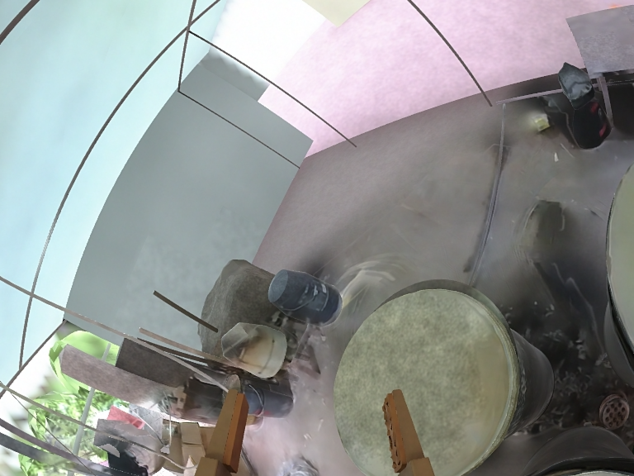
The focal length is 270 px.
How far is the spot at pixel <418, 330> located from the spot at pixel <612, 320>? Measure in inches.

14.4 inches

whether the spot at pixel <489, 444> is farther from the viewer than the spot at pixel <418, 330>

no

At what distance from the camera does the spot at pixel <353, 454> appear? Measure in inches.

17.2 inches

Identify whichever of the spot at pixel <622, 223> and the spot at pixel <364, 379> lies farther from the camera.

the spot at pixel <364, 379>

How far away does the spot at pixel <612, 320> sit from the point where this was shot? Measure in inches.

8.3 inches

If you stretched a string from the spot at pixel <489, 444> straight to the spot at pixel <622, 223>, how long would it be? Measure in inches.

15.3 inches

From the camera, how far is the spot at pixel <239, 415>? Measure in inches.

3.6 inches

